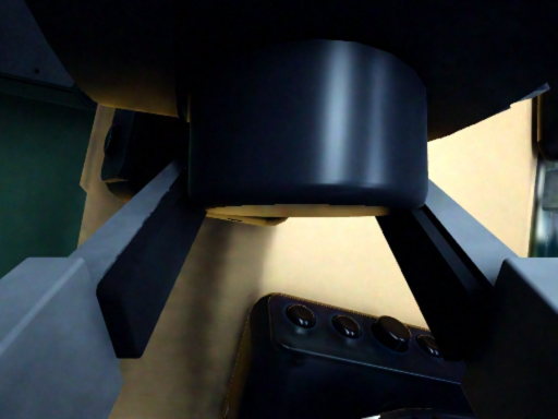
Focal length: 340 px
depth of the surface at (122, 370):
9.6 inches
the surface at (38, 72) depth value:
23.0 inches
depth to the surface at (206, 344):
10.1 inches
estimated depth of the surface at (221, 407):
10.2 inches
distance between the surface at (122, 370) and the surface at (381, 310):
8.1 inches
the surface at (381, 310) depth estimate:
11.4 inches
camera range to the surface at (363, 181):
1.7 inches
